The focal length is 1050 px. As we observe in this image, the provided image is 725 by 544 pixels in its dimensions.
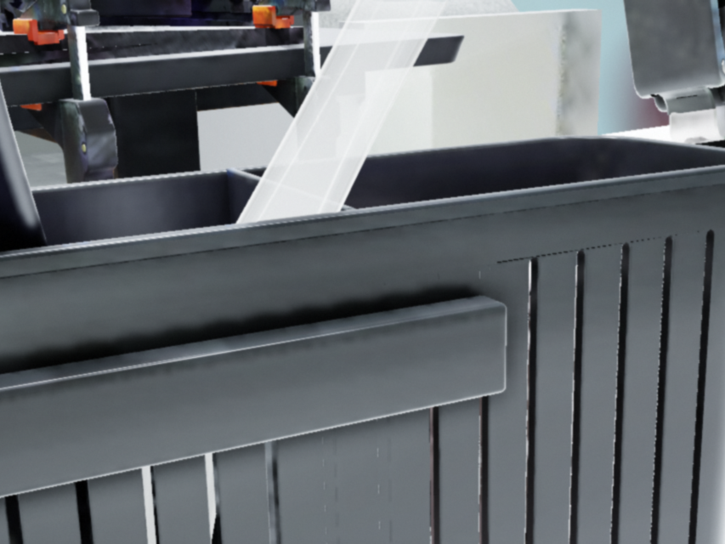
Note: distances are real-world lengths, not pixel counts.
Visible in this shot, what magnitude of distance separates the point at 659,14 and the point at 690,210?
0.164 meters

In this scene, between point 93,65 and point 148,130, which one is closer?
point 93,65

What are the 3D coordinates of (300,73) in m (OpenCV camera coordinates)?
(-0.053, -0.169, 0.894)

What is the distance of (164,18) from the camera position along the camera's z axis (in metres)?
1.052

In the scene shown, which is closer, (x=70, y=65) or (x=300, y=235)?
(x=300, y=235)

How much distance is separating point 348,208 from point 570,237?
0.043 meters

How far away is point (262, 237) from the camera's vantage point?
15.5 centimetres

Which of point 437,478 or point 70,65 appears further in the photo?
point 70,65

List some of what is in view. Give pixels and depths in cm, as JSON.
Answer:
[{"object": "clear ladle", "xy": [335, 114], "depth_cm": 14.2}]

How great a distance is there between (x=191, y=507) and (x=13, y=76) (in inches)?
25.58

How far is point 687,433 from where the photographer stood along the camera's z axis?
0.677ft

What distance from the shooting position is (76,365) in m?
0.147

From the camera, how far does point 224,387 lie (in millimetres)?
152

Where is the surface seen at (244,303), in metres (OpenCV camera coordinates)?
(-0.018, 0.005, 0.158)

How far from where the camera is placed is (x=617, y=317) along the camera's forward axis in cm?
19.2

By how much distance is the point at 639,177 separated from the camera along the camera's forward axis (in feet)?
0.611

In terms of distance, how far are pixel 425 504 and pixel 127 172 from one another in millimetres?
755

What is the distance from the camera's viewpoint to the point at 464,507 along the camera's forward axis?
186 mm
